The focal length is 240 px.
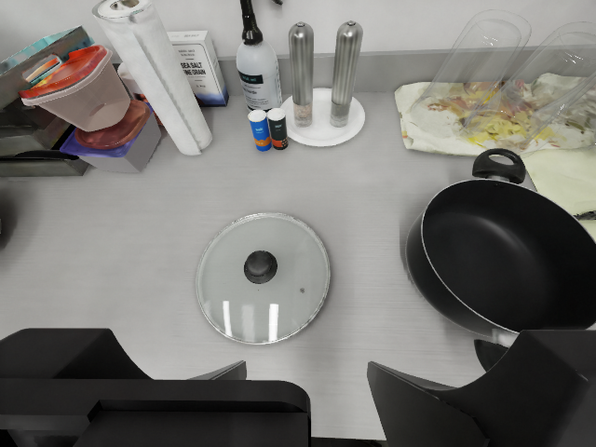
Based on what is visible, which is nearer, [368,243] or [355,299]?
[355,299]

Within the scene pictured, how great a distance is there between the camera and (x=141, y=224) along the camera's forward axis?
1.658 feet

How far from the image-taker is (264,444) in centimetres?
2.9

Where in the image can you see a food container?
(152, 128)

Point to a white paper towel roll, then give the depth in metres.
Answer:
(169, 85), 0.456 metres

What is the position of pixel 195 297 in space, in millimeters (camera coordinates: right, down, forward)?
(-187, 134, 428)

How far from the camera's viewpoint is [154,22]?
0.39m

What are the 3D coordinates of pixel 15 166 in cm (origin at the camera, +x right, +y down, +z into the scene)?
(-65.6, -13.3, 54.8)

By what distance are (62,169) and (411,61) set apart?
89.8 centimetres

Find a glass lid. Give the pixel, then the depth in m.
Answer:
(243,295), 0.396 m

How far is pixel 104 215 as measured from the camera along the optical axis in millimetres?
521

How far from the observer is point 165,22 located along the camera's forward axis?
22.19 inches

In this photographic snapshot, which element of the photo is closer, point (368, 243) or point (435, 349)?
point (435, 349)

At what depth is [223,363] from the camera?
37.7 centimetres

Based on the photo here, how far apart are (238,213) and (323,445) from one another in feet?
2.73

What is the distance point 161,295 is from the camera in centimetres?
43.2

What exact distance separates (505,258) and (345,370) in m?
0.35

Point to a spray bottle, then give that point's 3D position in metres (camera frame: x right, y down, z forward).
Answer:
(254, 86), at (-0.106, -0.335, 0.575)

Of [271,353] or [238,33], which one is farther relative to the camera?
[238,33]

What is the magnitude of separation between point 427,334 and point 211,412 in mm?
445

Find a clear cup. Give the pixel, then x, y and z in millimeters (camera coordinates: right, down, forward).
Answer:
(458, 91), at (332, -272, 488)

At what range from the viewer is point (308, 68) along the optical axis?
494 millimetres
